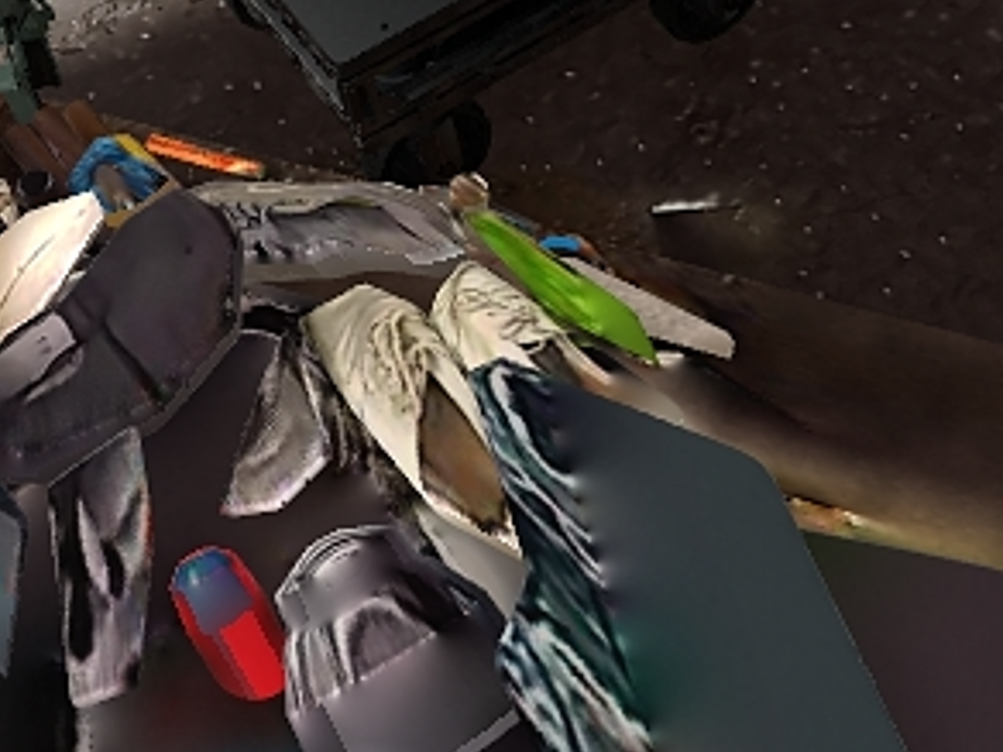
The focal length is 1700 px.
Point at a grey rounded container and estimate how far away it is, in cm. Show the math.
Pixel: (396, 654)
Edges: (285, 704), (497, 605)
Size in pixels = √((497 − 285)² + (704 − 605)²) = 234 px
Actual size ≈ 13.6 cm
Depth = focal length × actual size / size in pixels = 1700 × 13.6 / 234 = 98.8 cm
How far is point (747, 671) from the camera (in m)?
0.999
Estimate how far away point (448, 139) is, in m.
1.837
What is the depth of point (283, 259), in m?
1.306
